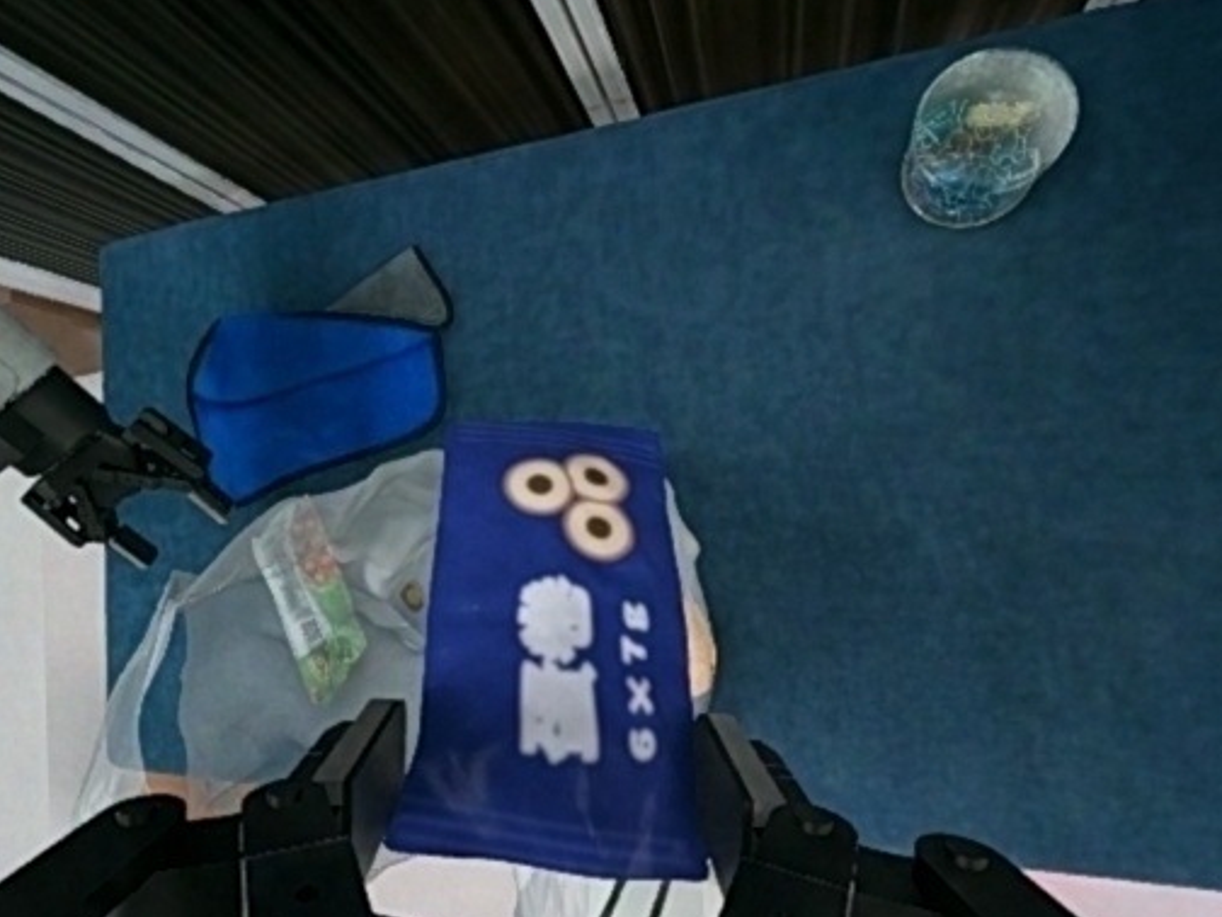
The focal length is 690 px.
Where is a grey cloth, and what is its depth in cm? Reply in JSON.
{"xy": [403, 275], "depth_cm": 66.4}
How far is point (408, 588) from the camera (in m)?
0.59
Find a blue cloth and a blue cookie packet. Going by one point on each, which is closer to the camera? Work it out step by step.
Blue cloth: at (357, 379), depth ≈ 67.7 cm
Blue cookie packet: at (602, 738), depth ≈ 13.8 cm
Depths: 13.8 < 67.7
Closer to the camera: blue cookie packet
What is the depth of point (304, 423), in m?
0.70
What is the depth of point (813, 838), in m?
0.10
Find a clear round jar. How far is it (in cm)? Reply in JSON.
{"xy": [949, 204], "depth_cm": 48.4}
